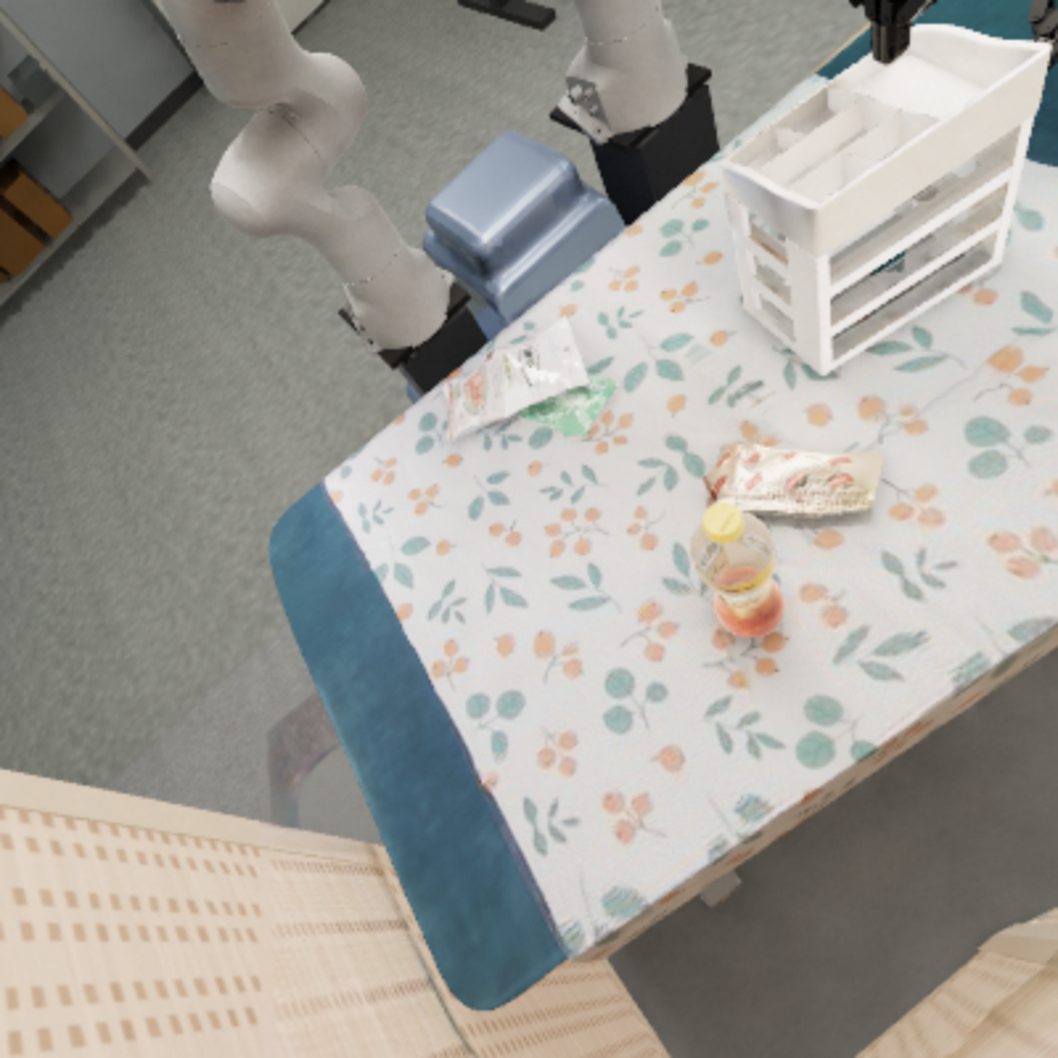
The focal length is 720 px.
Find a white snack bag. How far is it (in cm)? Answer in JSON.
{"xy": [477, 408], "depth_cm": 100.8}
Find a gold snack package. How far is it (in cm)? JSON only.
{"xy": [789, 472], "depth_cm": 75.6}
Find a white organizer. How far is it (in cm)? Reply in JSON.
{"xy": [985, 115], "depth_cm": 61.6}
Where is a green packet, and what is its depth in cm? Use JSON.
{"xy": [575, 400], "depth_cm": 96.5}
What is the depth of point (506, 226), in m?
1.16
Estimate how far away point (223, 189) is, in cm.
88.4
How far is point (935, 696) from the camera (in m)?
0.65
